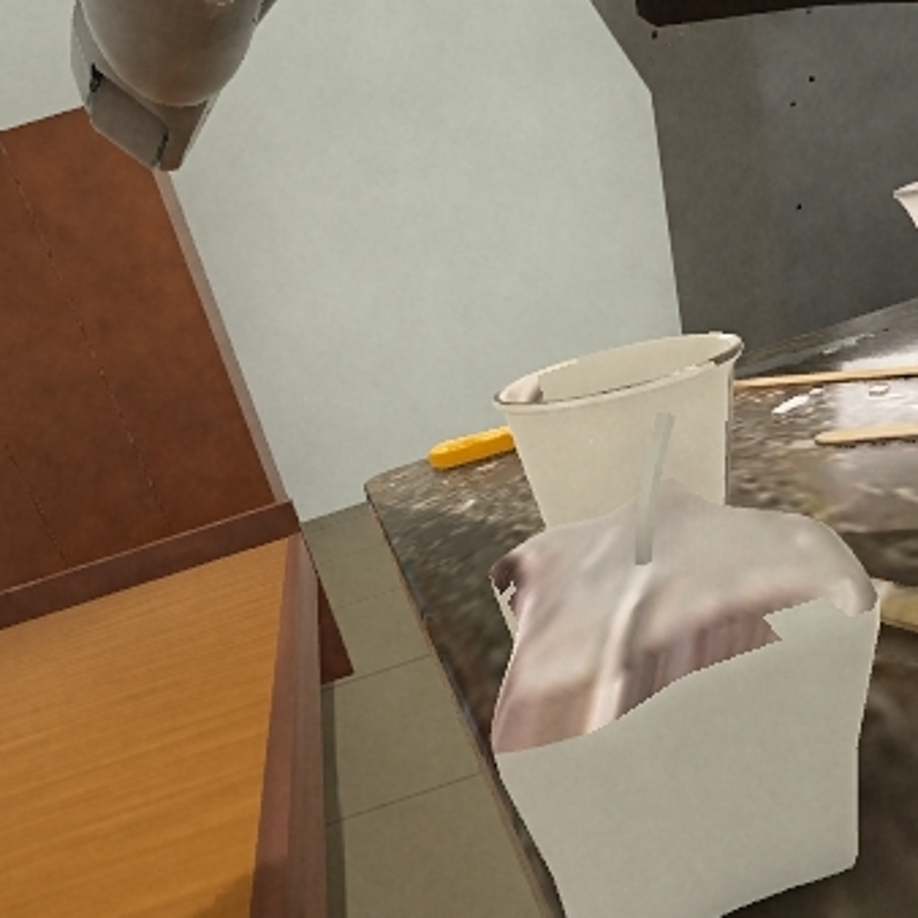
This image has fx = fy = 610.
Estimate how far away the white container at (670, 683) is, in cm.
6.2
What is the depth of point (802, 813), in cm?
7.0
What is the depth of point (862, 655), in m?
0.06
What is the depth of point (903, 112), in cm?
48.9
